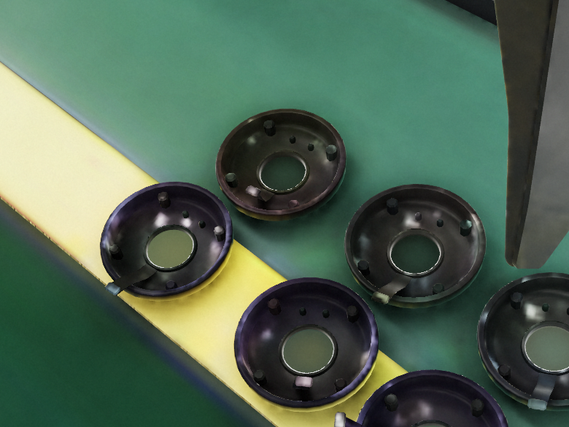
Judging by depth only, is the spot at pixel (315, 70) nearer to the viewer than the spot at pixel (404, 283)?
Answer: nope
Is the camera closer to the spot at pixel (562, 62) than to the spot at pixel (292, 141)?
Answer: yep
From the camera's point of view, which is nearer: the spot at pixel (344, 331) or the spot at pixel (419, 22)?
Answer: the spot at pixel (344, 331)
